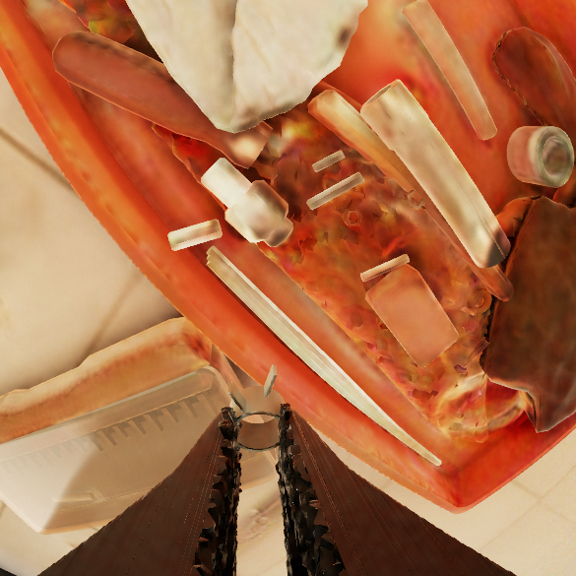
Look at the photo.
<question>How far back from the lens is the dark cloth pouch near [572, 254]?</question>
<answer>13.5cm</answer>
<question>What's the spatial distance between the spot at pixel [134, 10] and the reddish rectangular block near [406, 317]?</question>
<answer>14.3cm</answer>
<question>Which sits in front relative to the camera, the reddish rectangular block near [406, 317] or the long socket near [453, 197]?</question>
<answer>the long socket</answer>
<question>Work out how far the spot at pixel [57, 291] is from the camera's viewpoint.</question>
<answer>15.8cm</answer>
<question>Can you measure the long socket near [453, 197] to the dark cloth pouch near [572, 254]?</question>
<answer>7.7cm</answer>
